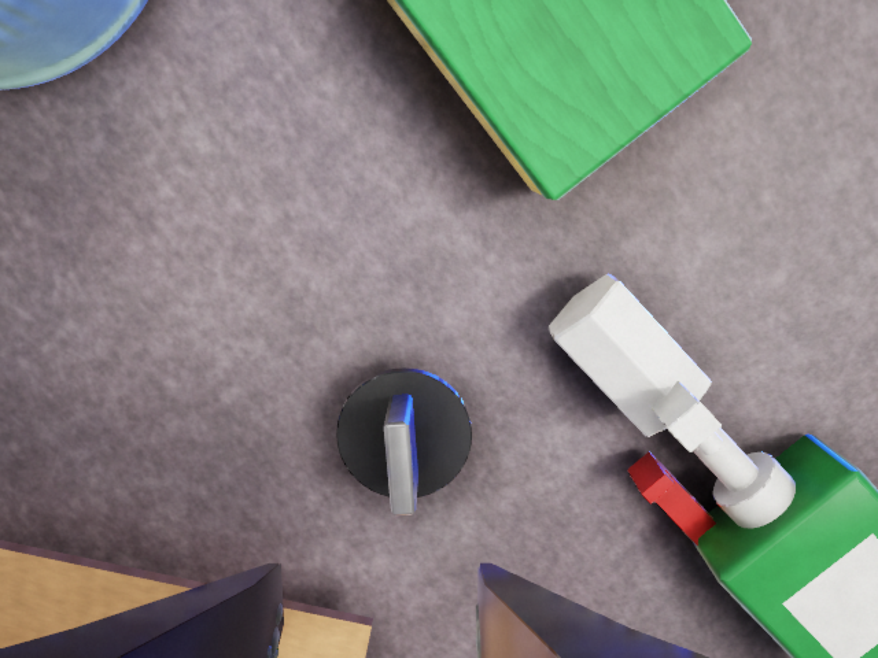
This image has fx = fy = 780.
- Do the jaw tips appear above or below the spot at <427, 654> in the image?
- Above.
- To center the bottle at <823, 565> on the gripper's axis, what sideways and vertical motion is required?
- Right 9.1 centimeters and down 2.4 centimeters.
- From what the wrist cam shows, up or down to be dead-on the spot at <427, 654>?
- Down.
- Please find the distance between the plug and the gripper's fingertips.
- 5.9 centimeters.
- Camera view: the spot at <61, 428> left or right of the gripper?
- Left.
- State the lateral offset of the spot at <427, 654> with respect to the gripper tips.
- Right 0.6 centimeters.
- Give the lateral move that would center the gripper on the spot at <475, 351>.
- Right 1.7 centimeters.
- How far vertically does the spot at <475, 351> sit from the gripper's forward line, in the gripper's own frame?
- Up 1.7 centimeters.
